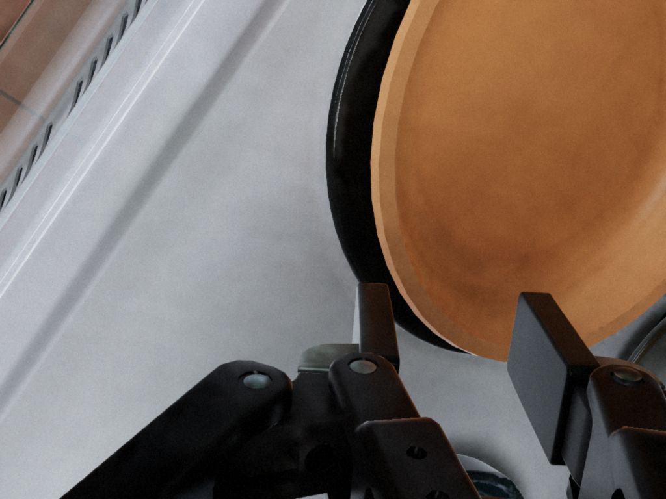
**Would point (661, 38) be more than 20 cm from the camera in this shot?**
yes

**From the camera, how far is point (266, 68) in centimeters? No need to be exact.**
24 cm

**Point (525, 82) vs point (58, 177): how much deeper into the scene is the first in centimeters? No need to be exact.**
4 cm

**Estimate the camera's range to point (265, 7). Measure in centimeters. No need to be exact.**
23 cm

**How much distance lies between point (171, 182) and point (266, 68), point to point in centimeters? No need to be exact.**
5 cm

